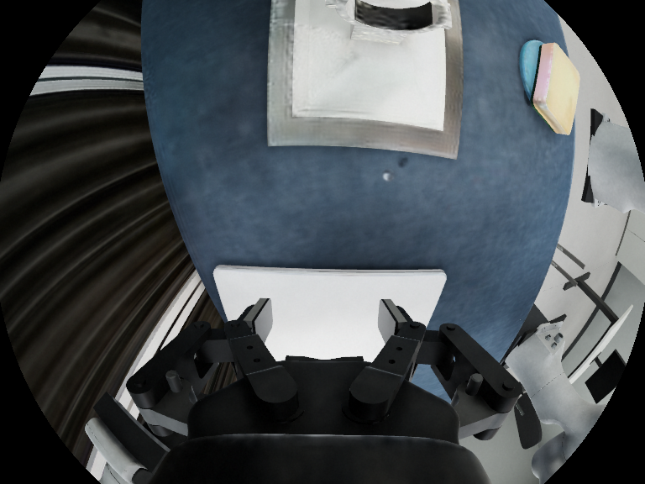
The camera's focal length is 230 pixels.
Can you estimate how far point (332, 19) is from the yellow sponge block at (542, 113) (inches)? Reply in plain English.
Roughly 10.0 inches.
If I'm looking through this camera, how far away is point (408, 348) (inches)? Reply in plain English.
Point (408, 348) sits about 2.9 inches away.
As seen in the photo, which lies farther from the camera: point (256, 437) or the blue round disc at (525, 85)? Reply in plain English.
The blue round disc at (525, 85), by depth.
